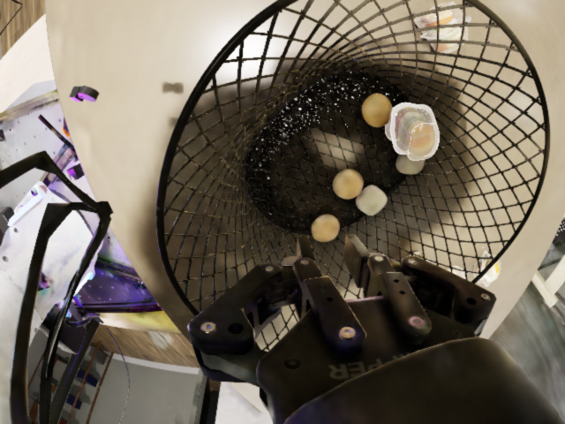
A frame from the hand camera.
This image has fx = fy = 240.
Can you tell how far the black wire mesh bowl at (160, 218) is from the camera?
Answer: The black wire mesh bowl at (160, 218) sits about 7.9 cm away.
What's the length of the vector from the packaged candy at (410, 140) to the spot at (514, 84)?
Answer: Estimated: 15.3 cm.
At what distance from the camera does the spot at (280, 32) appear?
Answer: The depth is 13.0 cm.
